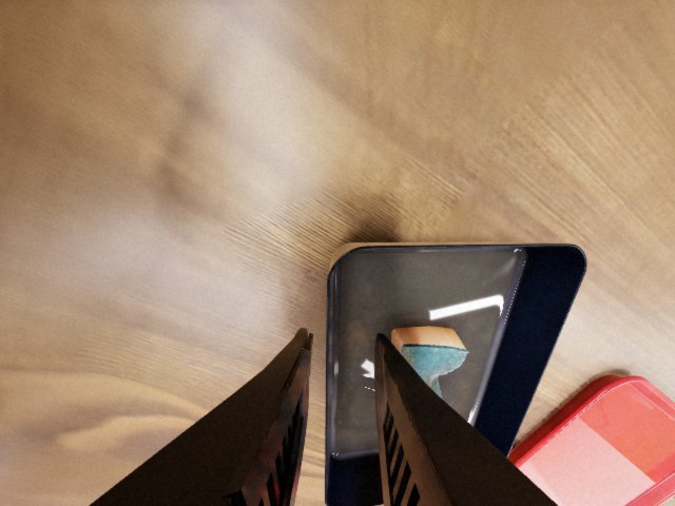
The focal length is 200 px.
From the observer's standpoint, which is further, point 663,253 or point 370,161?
point 663,253

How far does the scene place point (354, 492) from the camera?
0.20 meters

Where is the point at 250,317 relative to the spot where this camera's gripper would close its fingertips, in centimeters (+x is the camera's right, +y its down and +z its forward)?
(-7.7, 1.3, 7.4)

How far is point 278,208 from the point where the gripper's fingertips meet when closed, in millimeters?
102

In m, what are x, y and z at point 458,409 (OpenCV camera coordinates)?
(0.137, 0.177, 0.225)

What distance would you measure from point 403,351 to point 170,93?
23.8 centimetres

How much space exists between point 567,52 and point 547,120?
0.04 metres

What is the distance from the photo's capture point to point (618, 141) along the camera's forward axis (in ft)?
0.53

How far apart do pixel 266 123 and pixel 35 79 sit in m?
0.12

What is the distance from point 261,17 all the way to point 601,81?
0.792 ft

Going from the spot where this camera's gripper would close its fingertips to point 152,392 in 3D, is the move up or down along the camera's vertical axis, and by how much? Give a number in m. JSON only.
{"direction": "down", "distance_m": 0.083}

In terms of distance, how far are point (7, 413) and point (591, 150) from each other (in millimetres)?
531

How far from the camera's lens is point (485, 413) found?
218 mm

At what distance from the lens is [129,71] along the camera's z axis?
0.372 feet

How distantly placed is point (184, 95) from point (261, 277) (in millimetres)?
125

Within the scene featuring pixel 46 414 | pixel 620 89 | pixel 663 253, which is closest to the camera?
pixel 620 89

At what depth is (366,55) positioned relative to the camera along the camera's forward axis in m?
0.12

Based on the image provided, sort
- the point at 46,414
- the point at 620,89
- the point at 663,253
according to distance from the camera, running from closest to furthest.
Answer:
1. the point at 620,89
2. the point at 46,414
3. the point at 663,253

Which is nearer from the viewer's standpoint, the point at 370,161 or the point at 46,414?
the point at 370,161

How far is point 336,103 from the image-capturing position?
13.1 cm

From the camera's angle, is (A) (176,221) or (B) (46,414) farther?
(B) (46,414)

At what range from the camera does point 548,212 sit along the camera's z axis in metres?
0.17

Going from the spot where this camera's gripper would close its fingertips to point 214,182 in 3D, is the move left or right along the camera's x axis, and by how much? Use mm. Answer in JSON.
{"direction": "left", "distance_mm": 86}

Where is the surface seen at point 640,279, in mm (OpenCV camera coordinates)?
(323, 29, 212)

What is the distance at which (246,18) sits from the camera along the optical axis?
113 millimetres

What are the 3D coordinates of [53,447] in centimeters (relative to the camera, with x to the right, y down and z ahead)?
(-26.1, 17.9, 18.3)

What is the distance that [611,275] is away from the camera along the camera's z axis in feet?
0.67
